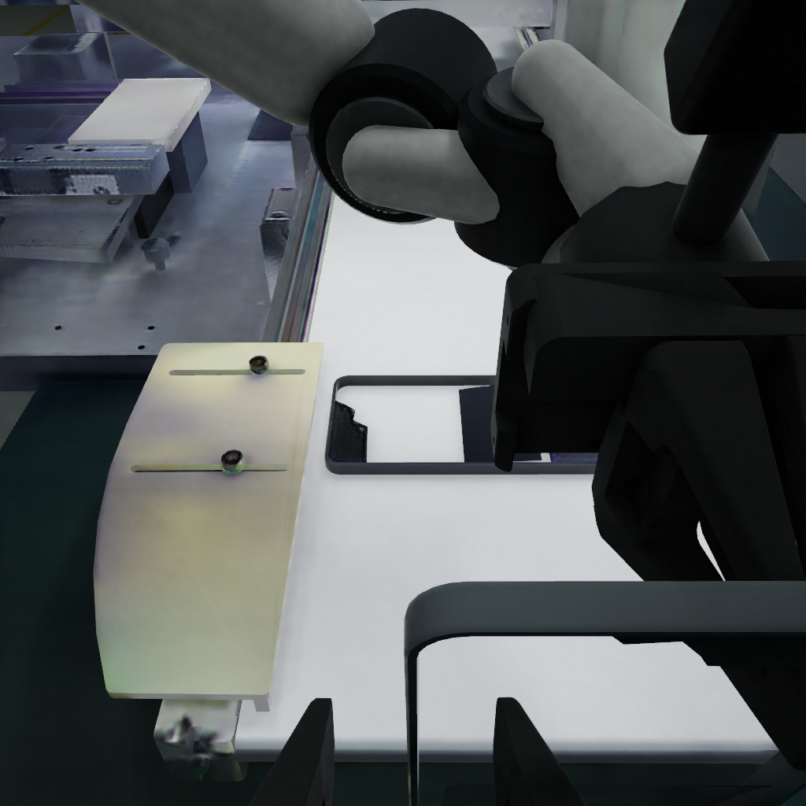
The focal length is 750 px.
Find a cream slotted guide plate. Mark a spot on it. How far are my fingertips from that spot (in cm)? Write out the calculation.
Where the fingertips would meet: at (414, 722), depth ≈ 12.8 cm
Cream slotted guide plate: at (230, 548), depth ≈ 33.6 cm
Ahead = object depth - fingertip depth = 33.6 - 12.8 = 20.8 cm
Right of the fingertips ≈ -7.9 cm
Down from the fingertips ≈ 1.1 cm
Distance = sqrt(ahead^2 + right^2 + down^2) = sqrt(20.8^2 + (-7.9)^2 + 1.1^2) = 22.3 cm
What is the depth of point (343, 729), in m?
0.286
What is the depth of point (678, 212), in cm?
18.7
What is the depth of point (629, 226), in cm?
20.1
